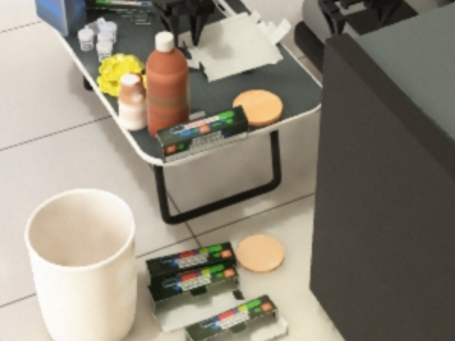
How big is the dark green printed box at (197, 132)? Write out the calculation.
Actual size ~ 16.6 cm
Edges: (156, 145), (247, 117)
Size in pixels = sqrt((247 - 156)**2 + (145 - 117)**2) = 95 px
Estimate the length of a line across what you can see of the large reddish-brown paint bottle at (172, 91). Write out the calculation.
Actual size ~ 7.5 cm
Edges: (146, 93), (189, 90)
Size in pixels = sqrt((189 - 146)**2 + (93 - 90)**2) = 43 px
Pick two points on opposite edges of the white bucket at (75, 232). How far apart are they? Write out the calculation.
Actual size ~ 17.0 cm
Edges: (33, 272), (136, 269)
Size in pixels = sqrt((136 - 33)**2 + (272 - 269)**2) = 103 px
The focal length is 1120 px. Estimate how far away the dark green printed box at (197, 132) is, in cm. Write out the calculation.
Distance = focal length * actual size / size in pixels = 1120 * 16.6 / 95 = 195.7 cm
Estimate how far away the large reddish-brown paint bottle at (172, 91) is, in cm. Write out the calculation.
Distance = focal length * actual size / size in pixels = 1120 * 7.5 / 43 = 195.3 cm
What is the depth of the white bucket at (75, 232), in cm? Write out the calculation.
Distance = focal length * actual size / size in pixels = 1120 * 17.0 / 103 = 184.9 cm
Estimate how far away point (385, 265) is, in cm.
166.5
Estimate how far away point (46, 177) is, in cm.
225.6
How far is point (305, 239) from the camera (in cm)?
212.6
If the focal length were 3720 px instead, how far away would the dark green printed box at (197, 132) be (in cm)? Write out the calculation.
Distance = focal length * actual size / size in pixels = 3720 * 16.6 / 95 = 650.0 cm
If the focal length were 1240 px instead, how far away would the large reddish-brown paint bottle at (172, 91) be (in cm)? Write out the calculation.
Distance = focal length * actual size / size in pixels = 1240 * 7.5 / 43 = 216.3 cm
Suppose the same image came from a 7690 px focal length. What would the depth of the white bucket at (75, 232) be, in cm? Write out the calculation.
Distance = focal length * actual size / size in pixels = 7690 * 17.0 / 103 = 1269.2 cm
